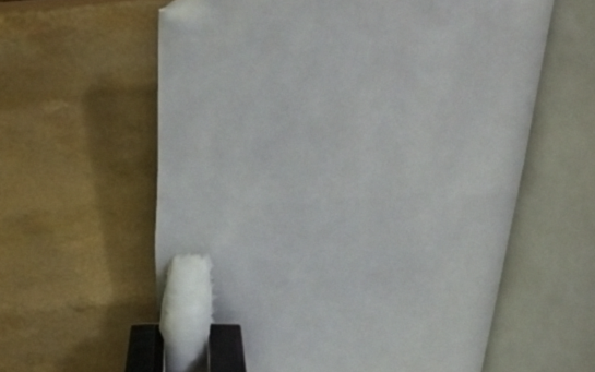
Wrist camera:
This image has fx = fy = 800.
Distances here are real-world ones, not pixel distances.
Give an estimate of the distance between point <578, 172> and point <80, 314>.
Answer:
109 mm
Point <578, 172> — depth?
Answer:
157 mm
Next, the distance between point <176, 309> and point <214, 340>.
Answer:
10 mm
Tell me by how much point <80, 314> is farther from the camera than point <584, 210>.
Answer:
24 mm
